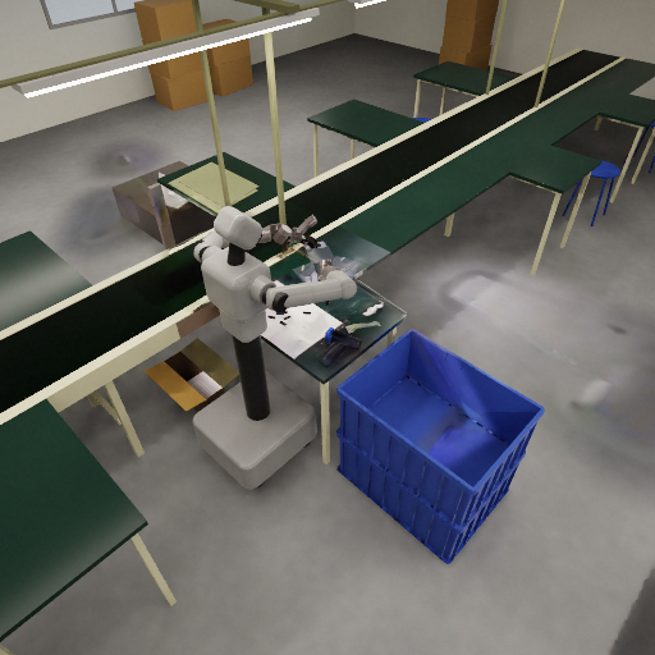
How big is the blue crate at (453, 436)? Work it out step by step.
Physical span ≈ 79.6 cm
Opposite edges: (368, 362), (507, 474)
Span in the image = sqrt((507 - 368)^2 + (474 - 362)^2) = 179 px
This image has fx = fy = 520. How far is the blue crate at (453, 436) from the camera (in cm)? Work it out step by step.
Depth = focal length * physical span / span in the image = 520 * 79.6 / 179 = 231.2 cm
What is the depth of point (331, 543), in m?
2.537
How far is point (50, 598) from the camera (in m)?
1.661
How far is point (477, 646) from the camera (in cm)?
220.6
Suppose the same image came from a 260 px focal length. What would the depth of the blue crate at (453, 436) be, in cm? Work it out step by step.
Depth = focal length * physical span / span in the image = 260 * 79.6 / 179 = 115.6 cm
